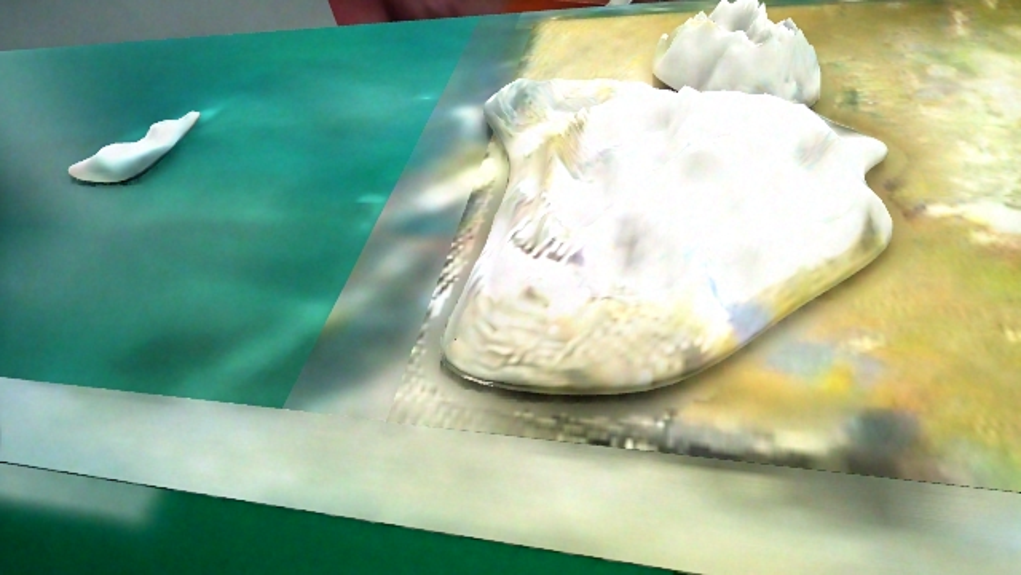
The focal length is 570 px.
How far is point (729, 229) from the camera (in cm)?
25.4
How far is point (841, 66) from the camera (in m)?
0.345
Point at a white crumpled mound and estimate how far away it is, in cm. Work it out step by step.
Position in the image: (643, 222)
Endpoints: (491, 227), (866, 265)
Apparent span = √((866 - 491)² + (265 - 227)²) = 377 px
Actual span ≈ 16.3 cm
Distance from the camera = focal length · actual span / apparent span = 570 · 16.3 / 377 = 24.6 cm
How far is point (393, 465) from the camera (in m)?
0.215
